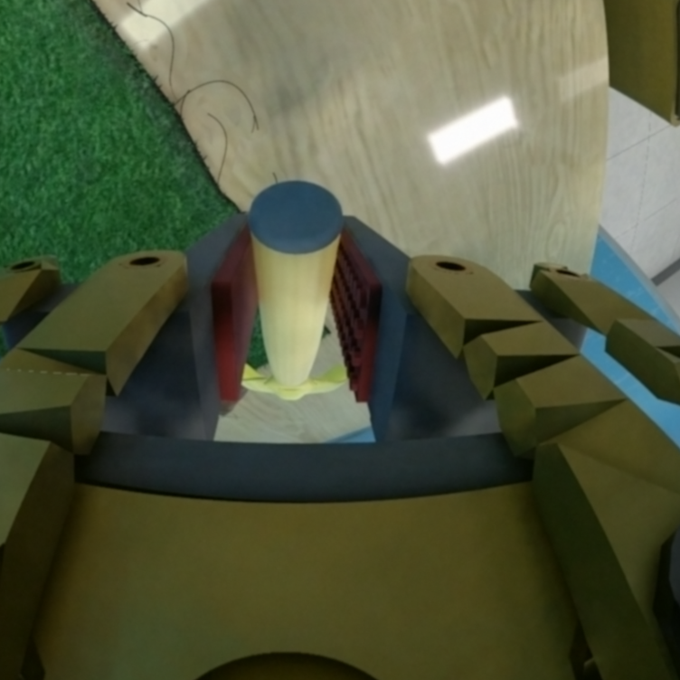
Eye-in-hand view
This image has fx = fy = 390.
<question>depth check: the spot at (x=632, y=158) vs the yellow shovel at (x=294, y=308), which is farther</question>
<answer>The spot at (x=632, y=158)</answer>
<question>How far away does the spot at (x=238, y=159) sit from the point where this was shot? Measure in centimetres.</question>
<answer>23.9 cm</answer>
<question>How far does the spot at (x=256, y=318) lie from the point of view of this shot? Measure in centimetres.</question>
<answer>36.9 cm</answer>
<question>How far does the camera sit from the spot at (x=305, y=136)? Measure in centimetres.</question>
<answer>23.9 cm</answer>
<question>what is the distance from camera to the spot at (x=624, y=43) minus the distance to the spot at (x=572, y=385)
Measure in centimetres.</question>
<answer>19.6 cm</answer>
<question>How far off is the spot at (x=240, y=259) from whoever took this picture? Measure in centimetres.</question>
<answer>6.4 cm</answer>
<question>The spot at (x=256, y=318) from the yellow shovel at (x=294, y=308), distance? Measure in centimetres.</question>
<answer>28.3 cm</answer>
